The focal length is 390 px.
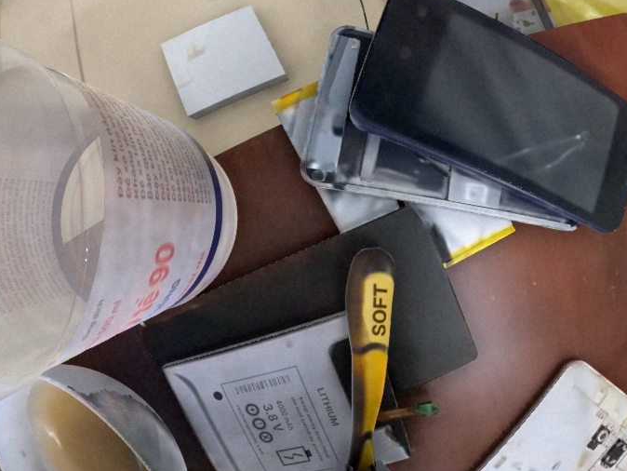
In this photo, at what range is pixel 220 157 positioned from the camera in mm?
165

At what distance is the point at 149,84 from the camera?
300 mm

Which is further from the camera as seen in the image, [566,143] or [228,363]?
[228,363]

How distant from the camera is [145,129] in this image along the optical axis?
0.283 ft

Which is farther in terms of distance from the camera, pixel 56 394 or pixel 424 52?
pixel 56 394

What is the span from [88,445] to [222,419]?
0.070m

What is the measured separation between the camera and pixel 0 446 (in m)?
0.134

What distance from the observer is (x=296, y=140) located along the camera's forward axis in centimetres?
15.3

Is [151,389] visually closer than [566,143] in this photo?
No

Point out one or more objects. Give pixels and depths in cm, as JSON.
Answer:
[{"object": "black phone", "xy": [415, 78], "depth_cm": 12.7}, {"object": "flat white box", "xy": [227, 74], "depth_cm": 27.5}]

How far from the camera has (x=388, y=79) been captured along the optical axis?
0.420 ft

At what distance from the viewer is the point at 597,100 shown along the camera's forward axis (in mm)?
118

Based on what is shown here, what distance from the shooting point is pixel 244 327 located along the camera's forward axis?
16.1 cm

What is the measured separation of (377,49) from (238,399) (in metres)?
0.151

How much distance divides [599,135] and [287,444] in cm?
18.4

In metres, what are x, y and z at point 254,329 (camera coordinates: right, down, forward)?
(-0.025, 0.039, 0.160)

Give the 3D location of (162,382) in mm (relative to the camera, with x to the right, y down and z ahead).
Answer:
(-76, 70, 175)

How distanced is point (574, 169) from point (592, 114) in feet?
0.082
